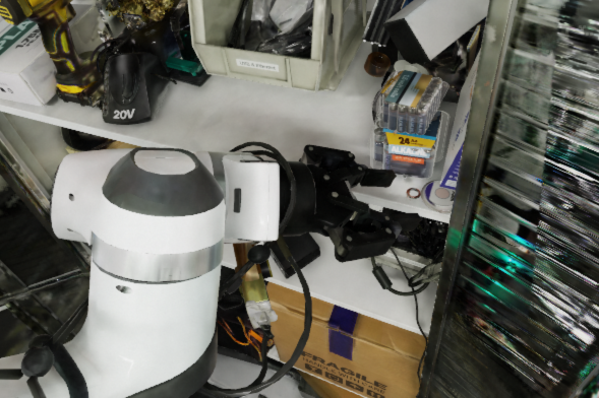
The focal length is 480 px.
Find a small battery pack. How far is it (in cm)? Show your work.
Pixel: (419, 103)
Edge pixels: (392, 130), (421, 73)
Apparent size = √((421 − 392)² + (130 − 73)²) = 64 px
True size ≈ 7.7 cm
Depth = focal length × true size ÷ apparent size = 480 × 7.7 ÷ 64 = 57.8 cm
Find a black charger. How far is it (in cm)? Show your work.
Pixel: (124, 91)
Edge pixels: (134, 123), (138, 53)
Apparent size = √((138 − 134)² + (123 − 53)²) = 70 px
True size ≈ 11.0 cm
Depth = focal length × true size ÷ apparent size = 480 × 11.0 ÷ 70 = 75.4 cm
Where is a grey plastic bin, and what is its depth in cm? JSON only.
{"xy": [206, 10], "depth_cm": 70.3}
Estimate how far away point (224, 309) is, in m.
1.101
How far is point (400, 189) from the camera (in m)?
0.577
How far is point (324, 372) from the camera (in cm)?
109.4
